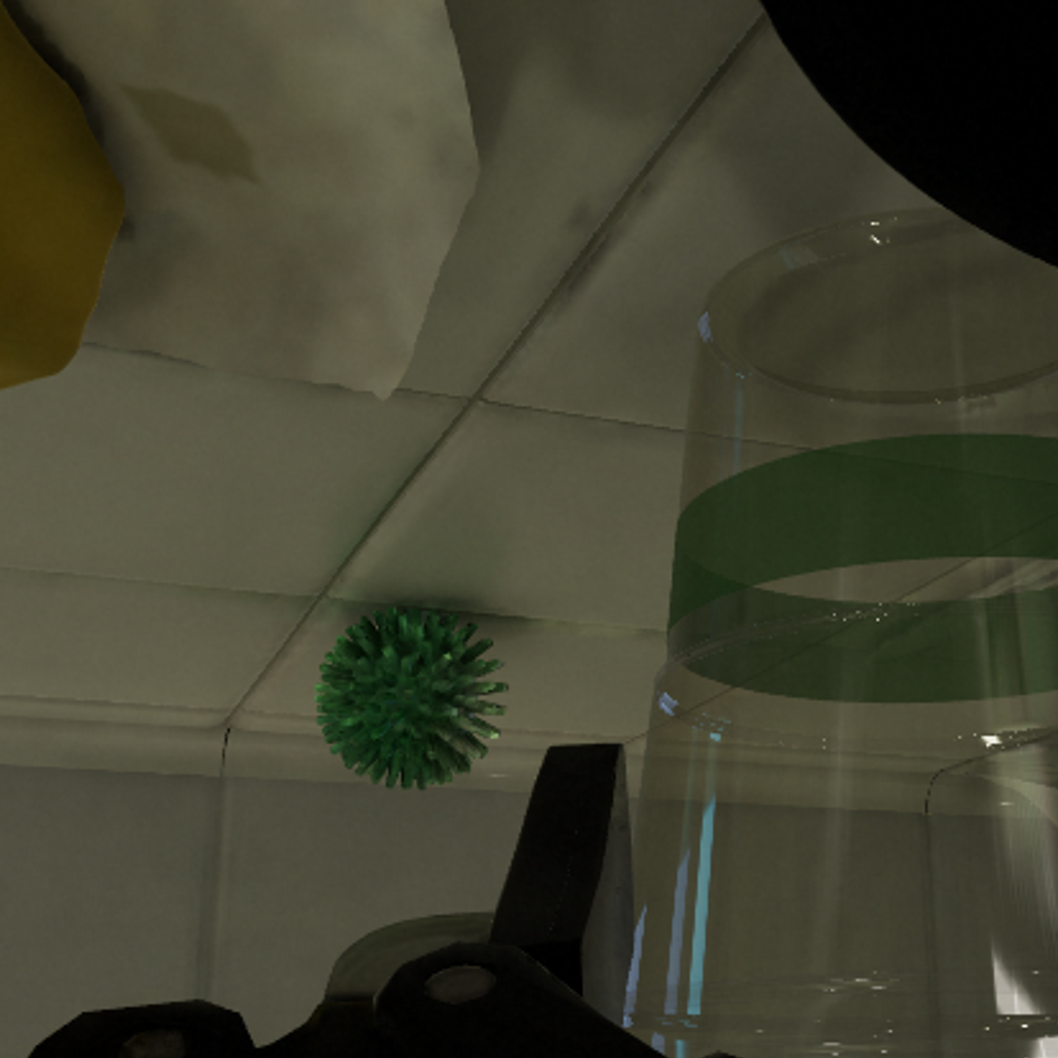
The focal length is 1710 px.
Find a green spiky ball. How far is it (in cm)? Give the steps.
Pixel: (428, 696)
Edges: (411, 608), (411, 789)
Size in pixels = 789 - 608 = 181 px
True size: about 3.7 cm
Depth = focal length * true size / size in pixels = 1710 * 3.7 / 181 = 35.0 cm
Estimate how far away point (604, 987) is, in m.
0.133
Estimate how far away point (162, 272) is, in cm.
18.5
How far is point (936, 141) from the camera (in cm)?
6.5
